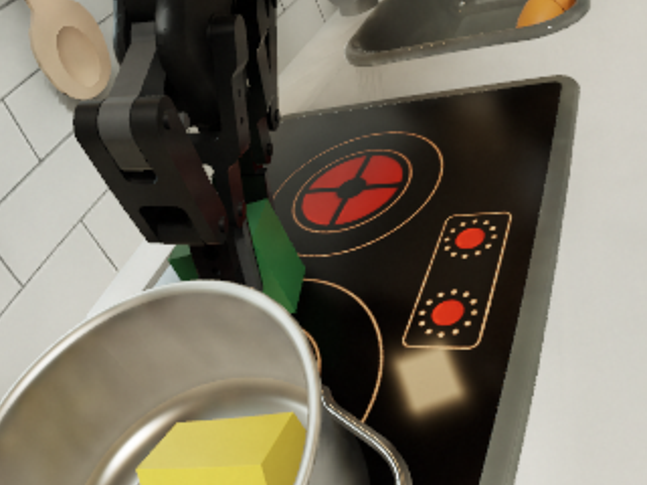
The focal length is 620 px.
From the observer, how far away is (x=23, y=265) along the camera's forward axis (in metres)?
0.283

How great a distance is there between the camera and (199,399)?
0.736ft

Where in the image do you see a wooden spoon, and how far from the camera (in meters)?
(77, 37), 0.281 meters

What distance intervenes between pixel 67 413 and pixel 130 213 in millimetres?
81

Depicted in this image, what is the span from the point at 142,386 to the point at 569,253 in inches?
6.32

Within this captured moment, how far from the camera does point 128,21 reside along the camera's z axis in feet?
0.515

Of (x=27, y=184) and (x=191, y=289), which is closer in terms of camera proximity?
(x=191, y=289)

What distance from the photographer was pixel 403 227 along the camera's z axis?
0.258 metres

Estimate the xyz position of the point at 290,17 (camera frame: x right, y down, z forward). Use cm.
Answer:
(-2.9, -17.6, 46.9)

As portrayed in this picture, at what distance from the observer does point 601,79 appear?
281mm

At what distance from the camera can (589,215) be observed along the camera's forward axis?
22.0 cm

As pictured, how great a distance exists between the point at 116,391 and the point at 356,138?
0.185 meters

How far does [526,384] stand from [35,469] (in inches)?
6.38

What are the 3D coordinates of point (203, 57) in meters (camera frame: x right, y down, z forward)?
(-0.036, -0.052, 0.173)

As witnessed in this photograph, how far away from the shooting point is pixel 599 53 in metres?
0.300

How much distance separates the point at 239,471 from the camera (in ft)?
0.477
